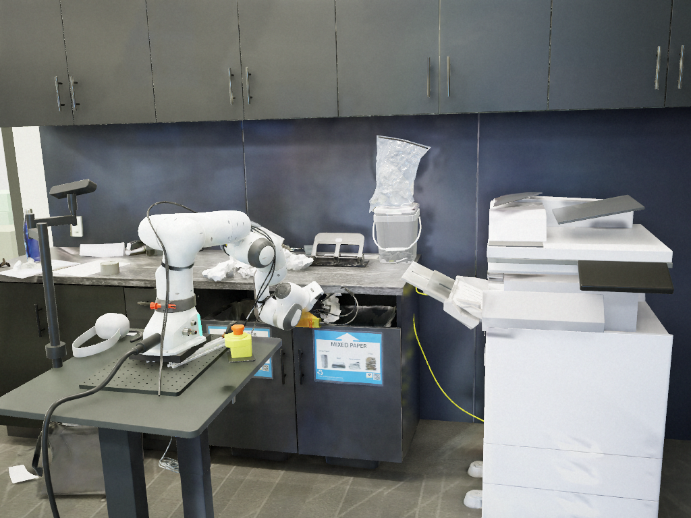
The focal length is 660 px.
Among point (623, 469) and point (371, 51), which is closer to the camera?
point (623, 469)

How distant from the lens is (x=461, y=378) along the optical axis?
327.4 cm

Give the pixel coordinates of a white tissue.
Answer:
(225,272)

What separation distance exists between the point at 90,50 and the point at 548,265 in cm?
222.4

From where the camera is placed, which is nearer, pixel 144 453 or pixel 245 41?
pixel 245 41

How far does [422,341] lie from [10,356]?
1.976 metres

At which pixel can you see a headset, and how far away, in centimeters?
(117, 322), 217.8 centimeters

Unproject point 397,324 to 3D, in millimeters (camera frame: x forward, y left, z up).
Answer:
(2662, -212, -264)

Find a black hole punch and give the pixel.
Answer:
(351, 239)

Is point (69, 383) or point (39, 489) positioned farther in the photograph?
point (39, 489)

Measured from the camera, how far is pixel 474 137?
9.881 ft

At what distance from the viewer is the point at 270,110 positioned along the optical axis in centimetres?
287.3

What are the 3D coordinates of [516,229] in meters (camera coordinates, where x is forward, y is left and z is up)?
(2.362, -0.615, 0.105)

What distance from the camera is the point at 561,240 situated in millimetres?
2377

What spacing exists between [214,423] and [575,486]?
1525mm

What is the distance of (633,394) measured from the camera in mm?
2202

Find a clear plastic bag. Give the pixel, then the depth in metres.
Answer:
[393, 156], 2.991 metres

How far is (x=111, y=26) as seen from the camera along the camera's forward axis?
9.698ft

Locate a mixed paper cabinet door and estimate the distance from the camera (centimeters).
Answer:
(341, 396), 276.5 centimeters

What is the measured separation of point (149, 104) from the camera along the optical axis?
299.5 centimetres

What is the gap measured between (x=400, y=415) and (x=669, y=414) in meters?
1.340

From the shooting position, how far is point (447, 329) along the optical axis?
3.237m

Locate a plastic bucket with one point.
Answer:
[397,233]
